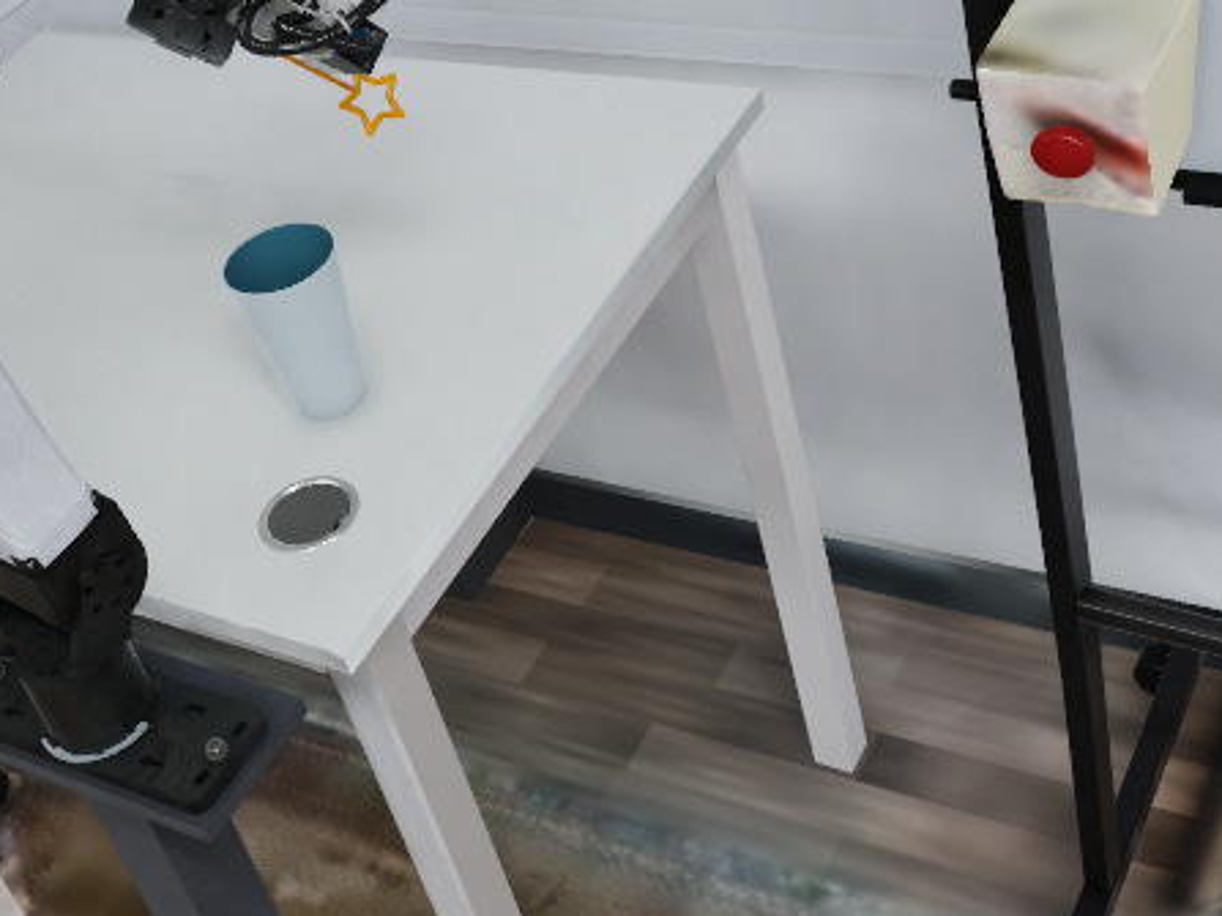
### How long is the cup @ (302, 293) in reality? Roughly is fine.
Roughly 14 cm.

### What does the cup @ (302, 293) measure across? Roughly is fine.
Around 7 cm across.

### From the cup @ (302, 293), how far is the cream box @ (1114, 88)? Roughly is fine.
Somewhere around 52 cm.

